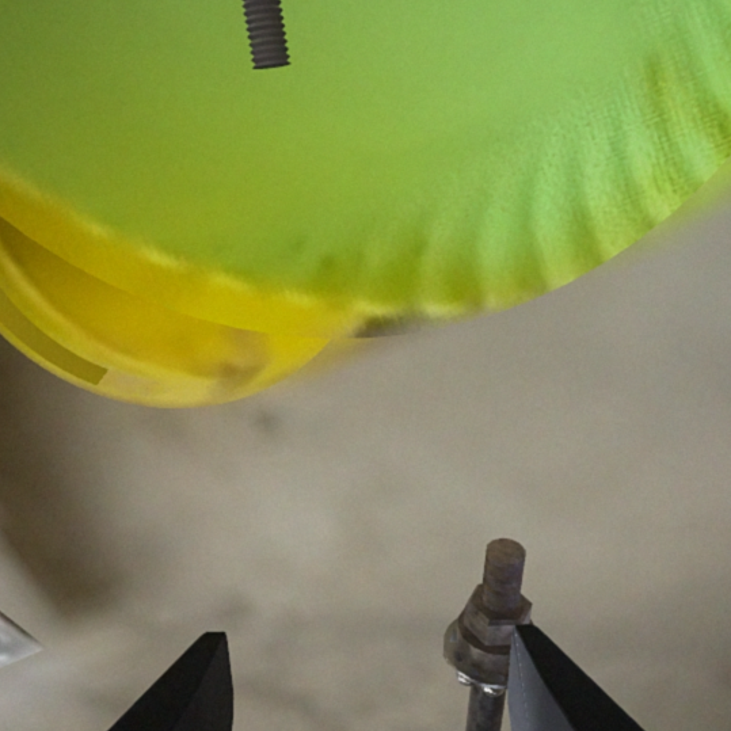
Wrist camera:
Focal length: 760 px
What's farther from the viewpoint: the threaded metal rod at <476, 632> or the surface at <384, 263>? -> threaded metal rod at <476, 632>
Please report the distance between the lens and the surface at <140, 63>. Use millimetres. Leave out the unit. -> 133
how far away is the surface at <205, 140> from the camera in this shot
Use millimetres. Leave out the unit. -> 134
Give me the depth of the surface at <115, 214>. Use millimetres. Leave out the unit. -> 133
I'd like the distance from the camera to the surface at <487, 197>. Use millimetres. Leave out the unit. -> 136
